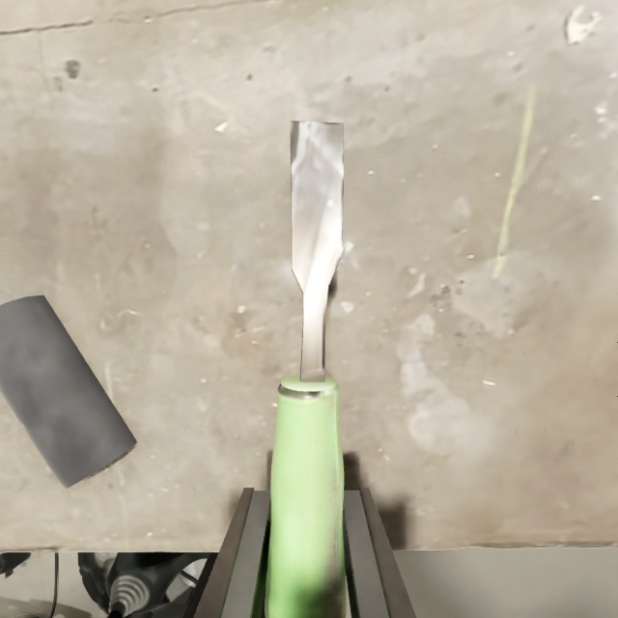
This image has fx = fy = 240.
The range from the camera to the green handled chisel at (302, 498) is 7.9 centimeters.
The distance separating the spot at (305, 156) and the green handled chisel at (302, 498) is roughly 12.2 centimeters.
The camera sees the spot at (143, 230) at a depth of 15.0 centimeters.
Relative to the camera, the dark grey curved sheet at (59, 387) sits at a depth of 14.4 centimeters.
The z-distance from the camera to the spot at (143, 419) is 15.7 centimeters.
